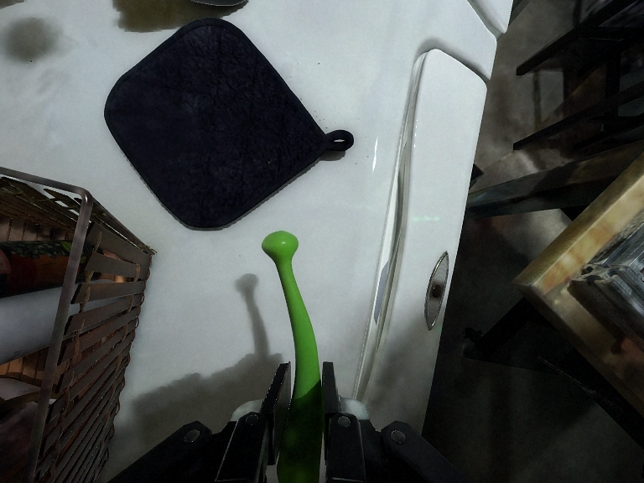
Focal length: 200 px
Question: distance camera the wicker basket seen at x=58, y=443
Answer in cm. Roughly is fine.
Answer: About 12 cm

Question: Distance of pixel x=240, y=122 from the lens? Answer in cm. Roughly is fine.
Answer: About 18 cm

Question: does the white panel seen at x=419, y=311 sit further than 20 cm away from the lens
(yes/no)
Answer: Yes

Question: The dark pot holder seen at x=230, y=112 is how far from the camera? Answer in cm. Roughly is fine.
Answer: About 18 cm

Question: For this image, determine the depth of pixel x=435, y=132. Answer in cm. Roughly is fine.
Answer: About 23 cm

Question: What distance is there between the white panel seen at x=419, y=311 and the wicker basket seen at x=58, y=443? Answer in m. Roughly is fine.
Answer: About 0.31 m

